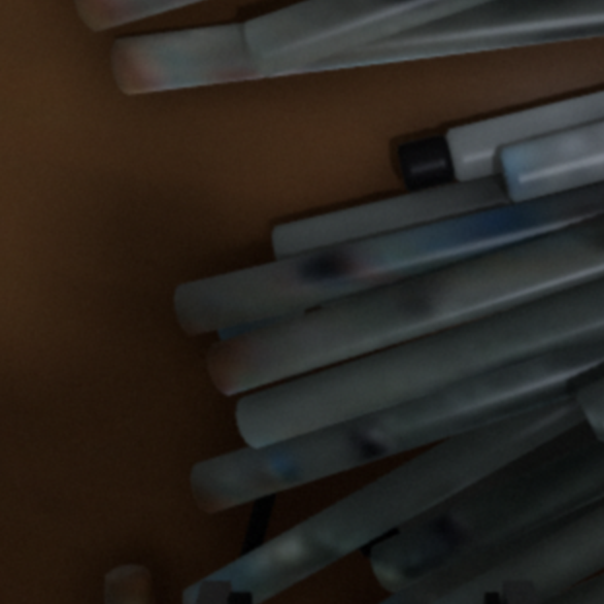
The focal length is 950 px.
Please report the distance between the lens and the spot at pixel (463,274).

around 15.4 cm

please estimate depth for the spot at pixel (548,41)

around 16.0 cm

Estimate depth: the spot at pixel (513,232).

around 15.6 cm

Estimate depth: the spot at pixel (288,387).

around 16.6 cm

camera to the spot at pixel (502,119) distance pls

around 16.2 cm

